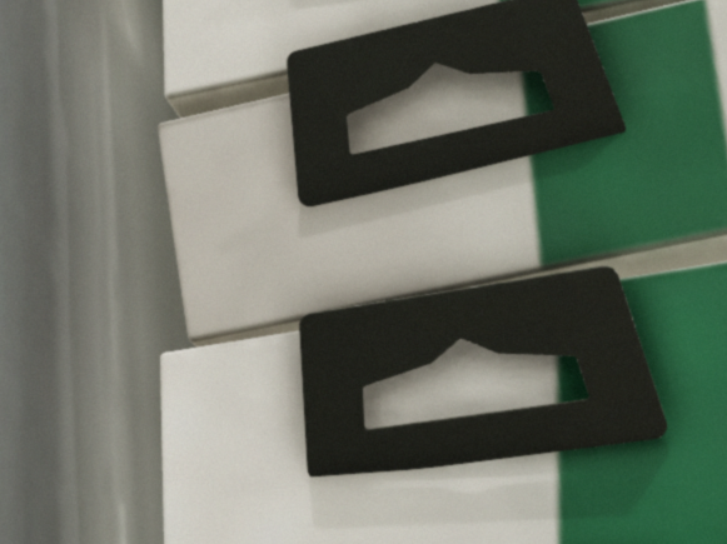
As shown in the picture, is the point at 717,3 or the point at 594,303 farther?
the point at 717,3

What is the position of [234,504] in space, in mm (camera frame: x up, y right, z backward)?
(-36, -20, -201)

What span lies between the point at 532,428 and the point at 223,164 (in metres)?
0.070

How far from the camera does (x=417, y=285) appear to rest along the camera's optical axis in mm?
207

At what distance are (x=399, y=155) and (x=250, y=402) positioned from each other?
4.7 centimetres

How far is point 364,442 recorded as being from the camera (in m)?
0.198

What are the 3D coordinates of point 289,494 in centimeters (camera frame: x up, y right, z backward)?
(-3.4, -1.1, -20.0)

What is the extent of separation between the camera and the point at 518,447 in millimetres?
194

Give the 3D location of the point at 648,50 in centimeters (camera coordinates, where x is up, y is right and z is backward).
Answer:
(3.5, 4.5, -21.4)

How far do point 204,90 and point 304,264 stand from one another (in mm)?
39

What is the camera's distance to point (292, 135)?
0.728 ft

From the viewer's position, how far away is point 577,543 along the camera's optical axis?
18.9 cm

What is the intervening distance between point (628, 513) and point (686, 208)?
4.8 centimetres

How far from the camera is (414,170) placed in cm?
21.3

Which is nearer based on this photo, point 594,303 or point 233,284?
point 594,303

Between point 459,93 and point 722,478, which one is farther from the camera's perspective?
point 459,93

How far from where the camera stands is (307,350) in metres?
0.196

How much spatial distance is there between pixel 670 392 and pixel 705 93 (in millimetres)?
48

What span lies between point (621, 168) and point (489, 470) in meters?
0.052

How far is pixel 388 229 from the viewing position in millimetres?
212

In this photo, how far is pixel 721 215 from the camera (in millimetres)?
201
